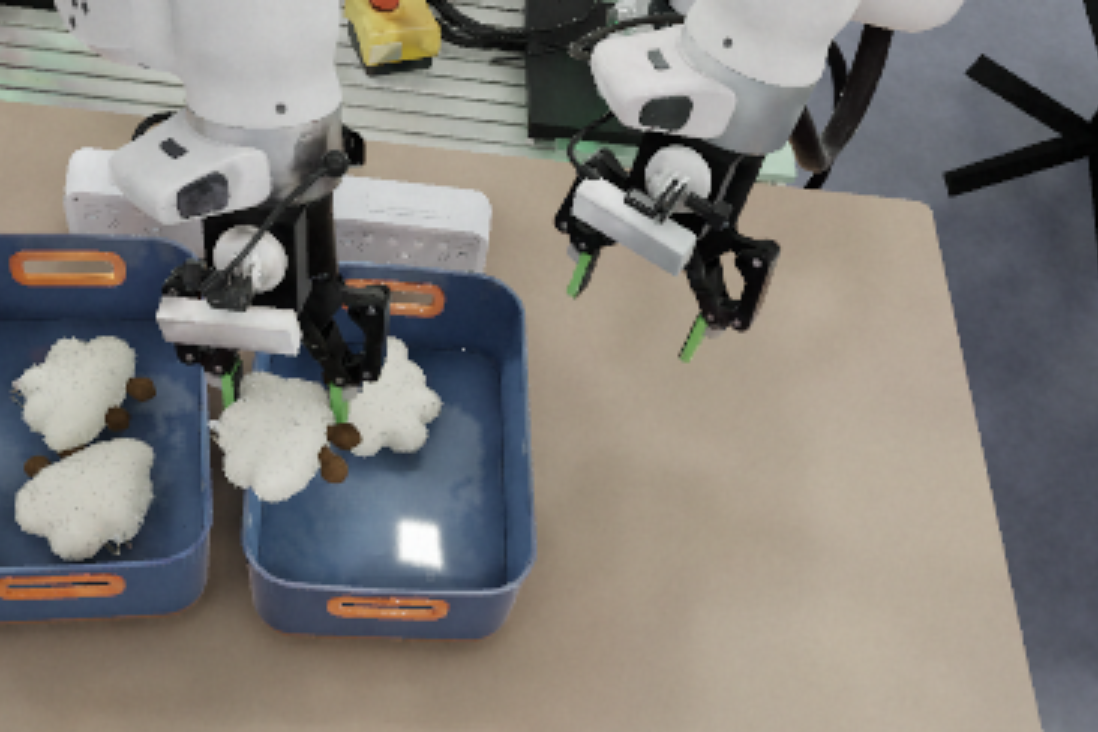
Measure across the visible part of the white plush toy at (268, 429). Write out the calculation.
Actual span: about 8.8 cm
Edge pixels: (225, 408), (347, 469)
Span in pixels = sqrt((347 - 225)^2 + (469 - 408)^2) = 136 px
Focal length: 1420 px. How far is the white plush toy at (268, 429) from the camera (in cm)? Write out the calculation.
Depth = focal length * actual span / span in pixels = 1420 * 8.8 / 136 = 91.9 cm
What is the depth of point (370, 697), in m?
1.008
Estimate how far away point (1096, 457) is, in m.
2.427
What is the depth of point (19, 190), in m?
1.173
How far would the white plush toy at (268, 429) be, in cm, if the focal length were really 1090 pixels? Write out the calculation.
Depth = focal length * actual span / span in pixels = 1090 * 8.8 / 136 = 70.5 cm
